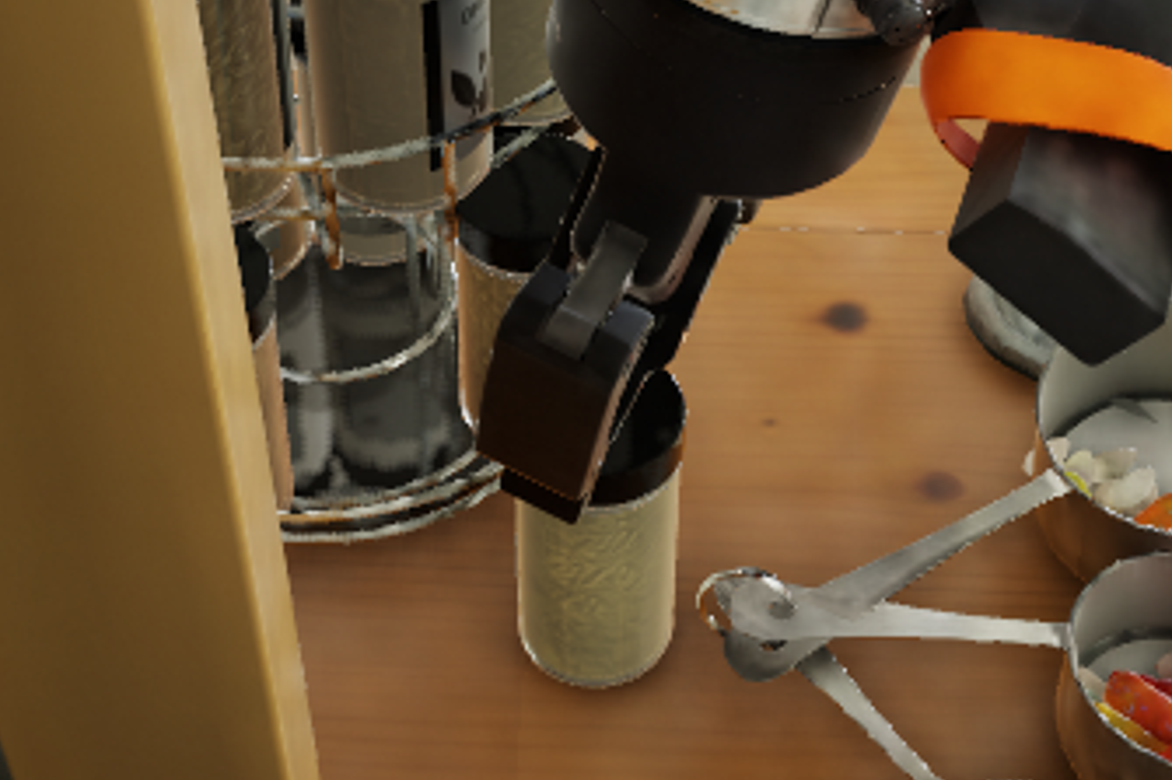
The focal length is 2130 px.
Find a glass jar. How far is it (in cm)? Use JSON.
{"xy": [572, 585], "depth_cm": 55.6}
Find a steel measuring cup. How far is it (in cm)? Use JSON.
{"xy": [1170, 589], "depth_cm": 59.9}
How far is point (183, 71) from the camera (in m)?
0.246
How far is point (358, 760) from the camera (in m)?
0.565
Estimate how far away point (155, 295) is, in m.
0.260
